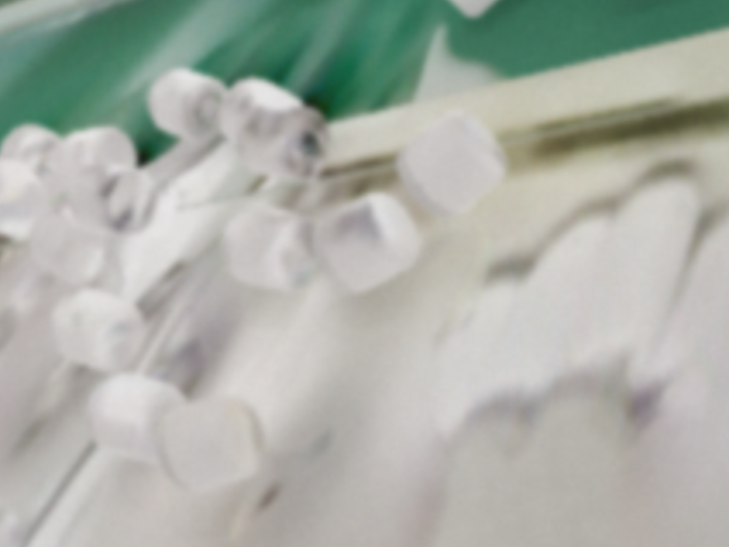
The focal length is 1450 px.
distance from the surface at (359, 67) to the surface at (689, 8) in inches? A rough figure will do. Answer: 12 in
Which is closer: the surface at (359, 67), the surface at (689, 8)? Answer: The surface at (689, 8)
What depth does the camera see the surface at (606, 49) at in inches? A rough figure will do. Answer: 41 in
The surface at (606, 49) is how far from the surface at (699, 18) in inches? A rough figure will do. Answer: 3 in
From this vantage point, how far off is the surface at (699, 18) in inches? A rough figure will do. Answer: 39 in
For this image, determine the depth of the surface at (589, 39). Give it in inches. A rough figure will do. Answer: 41 in
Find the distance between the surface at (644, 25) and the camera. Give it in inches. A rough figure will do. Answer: 40 in
